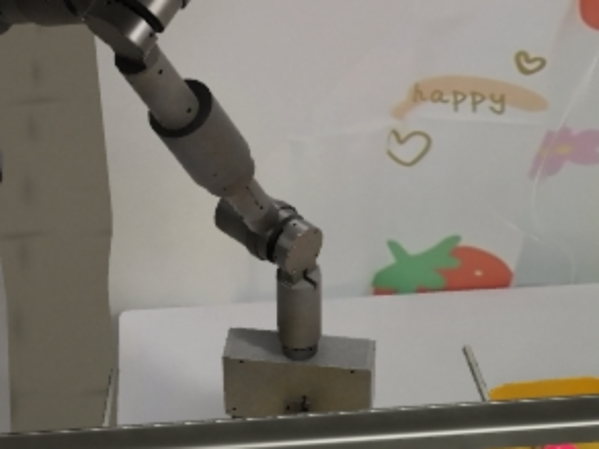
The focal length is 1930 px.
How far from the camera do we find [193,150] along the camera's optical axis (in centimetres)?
166.0

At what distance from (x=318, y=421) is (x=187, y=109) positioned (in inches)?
34.67

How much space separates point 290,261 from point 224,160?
16.6 centimetres

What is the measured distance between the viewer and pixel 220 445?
0.769 m

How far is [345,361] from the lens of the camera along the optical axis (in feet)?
6.241

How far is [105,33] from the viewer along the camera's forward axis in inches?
61.03

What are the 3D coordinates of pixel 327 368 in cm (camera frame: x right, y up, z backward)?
(2.7, -14.1, -189.9)

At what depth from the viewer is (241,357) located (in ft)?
6.260

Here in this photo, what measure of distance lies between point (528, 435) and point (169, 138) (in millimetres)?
906

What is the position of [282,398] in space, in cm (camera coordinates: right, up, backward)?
(-1.7, -17.5, -193.6)

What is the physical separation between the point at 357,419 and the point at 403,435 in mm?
19

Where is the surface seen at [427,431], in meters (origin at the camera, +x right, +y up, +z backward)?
(0.051, -0.083, -0.773)

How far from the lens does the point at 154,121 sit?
5.436 ft

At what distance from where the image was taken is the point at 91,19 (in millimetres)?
1538

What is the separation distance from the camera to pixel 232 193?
173.5 cm

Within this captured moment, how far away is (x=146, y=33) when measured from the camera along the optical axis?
1.531 metres
